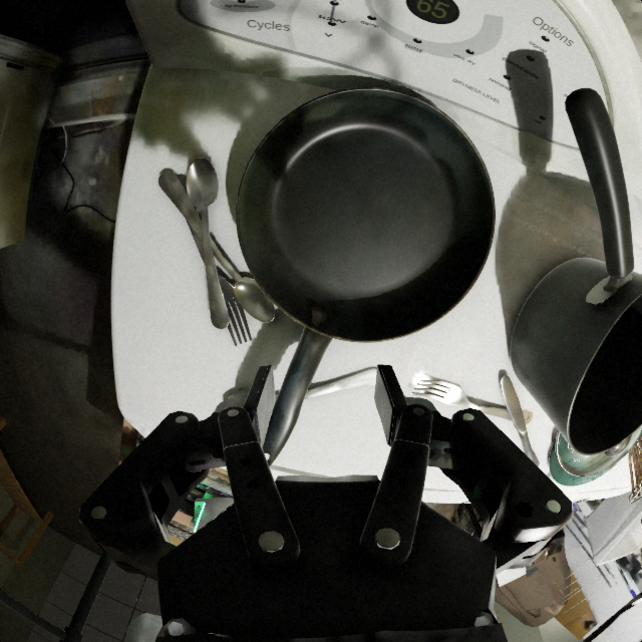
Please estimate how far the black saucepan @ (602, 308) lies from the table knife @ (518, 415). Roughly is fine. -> About 20 cm.
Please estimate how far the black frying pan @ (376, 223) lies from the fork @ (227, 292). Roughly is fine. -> About 15 cm.
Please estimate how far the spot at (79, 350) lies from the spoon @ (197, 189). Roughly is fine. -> About 170 cm.
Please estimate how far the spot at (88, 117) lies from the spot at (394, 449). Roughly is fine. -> About 146 cm.
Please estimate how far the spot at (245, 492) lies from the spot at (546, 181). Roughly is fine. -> About 34 cm.
